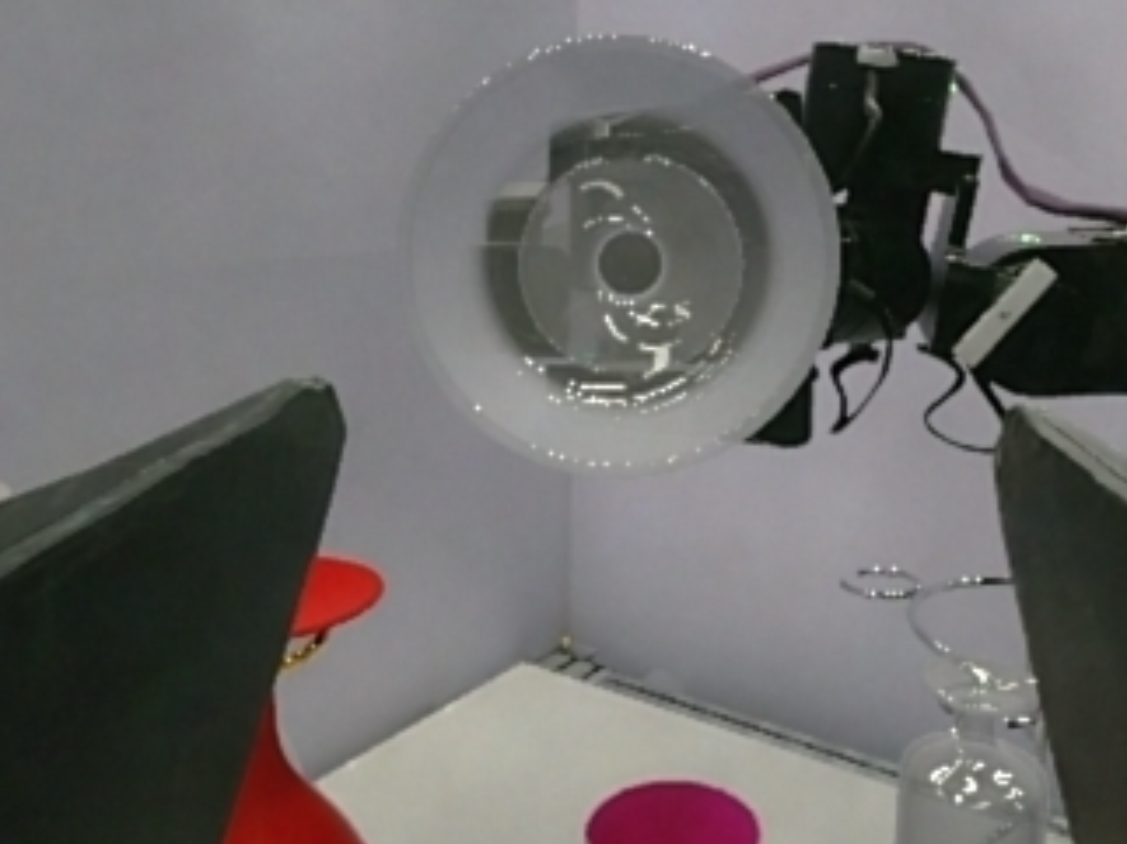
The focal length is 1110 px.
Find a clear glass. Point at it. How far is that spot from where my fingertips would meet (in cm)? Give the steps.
Where the fingertips would meet: pixel (663, 381), depth ≈ 14.3 cm
Clear glass: pixel (593, 271), depth ≈ 24.6 cm
Forward = object depth - fingertip depth = 24.6 - 14.3 = 10.3 cm
Right of the fingertips ≈ -2.0 cm
Down from the fingertips ≈ -1.6 cm
Total distance = sqrt(forward^2 + right^2 + down^2) = sqrt(10.3^2 + (-2.0)^2 + (-1.6)^2) = 10.6 cm
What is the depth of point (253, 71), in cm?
75.3
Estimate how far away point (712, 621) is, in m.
1.044
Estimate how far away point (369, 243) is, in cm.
85.6
